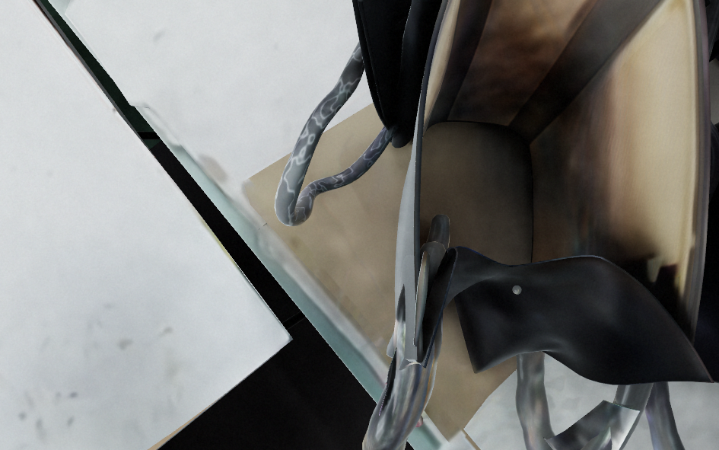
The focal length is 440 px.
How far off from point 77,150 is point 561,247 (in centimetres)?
46.3

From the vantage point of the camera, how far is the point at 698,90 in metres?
0.194

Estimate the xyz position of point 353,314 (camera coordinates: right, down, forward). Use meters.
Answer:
(-0.005, 0.080, 0.391)

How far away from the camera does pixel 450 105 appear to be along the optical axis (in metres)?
0.386

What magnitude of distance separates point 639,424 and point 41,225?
1.903 ft

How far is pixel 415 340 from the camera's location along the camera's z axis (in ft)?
0.576

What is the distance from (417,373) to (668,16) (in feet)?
0.734

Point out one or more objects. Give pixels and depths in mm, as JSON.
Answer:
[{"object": "black tote bag", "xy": [380, 18], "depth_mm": 230}]

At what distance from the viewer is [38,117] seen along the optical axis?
45.5 cm

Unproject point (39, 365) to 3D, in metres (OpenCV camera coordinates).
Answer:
(-0.293, 0.129, 0.408)

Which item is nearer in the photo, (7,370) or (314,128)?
(314,128)

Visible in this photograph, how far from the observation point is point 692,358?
0.559 ft

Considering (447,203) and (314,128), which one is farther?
(447,203)

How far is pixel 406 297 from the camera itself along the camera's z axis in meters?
0.220

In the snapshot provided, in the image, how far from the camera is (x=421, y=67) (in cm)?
28.8

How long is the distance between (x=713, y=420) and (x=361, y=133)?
0.401 metres

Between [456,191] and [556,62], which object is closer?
[556,62]

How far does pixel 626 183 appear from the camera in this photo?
9.54 inches
